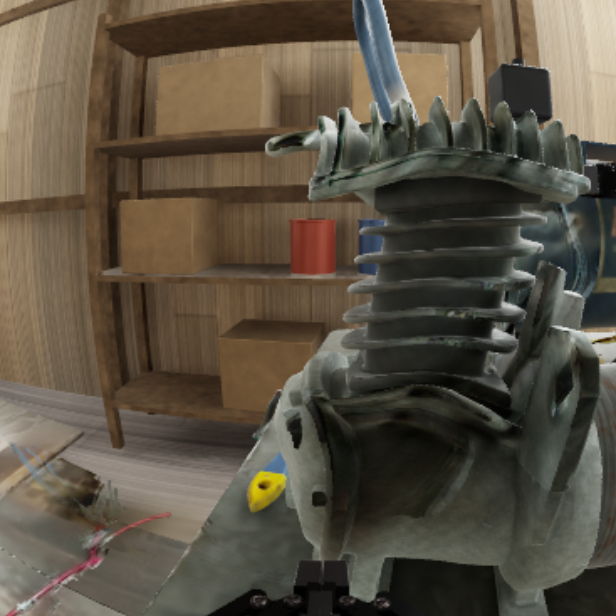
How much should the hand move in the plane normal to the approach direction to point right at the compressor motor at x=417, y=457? To center the compressor motor at x=417, y=457 on the tool axis, the gripper moves 4 cm to the right and 4 cm up.
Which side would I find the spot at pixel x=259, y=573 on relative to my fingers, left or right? From what I can see, left.
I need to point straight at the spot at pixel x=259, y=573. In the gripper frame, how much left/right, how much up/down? To center the spot at pixel x=259, y=573 on the tool axis, the gripper moves 4 cm to the left and 6 cm down.
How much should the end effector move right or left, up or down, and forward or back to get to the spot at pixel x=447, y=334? Go 5 cm to the right, 9 cm up and 3 cm forward.
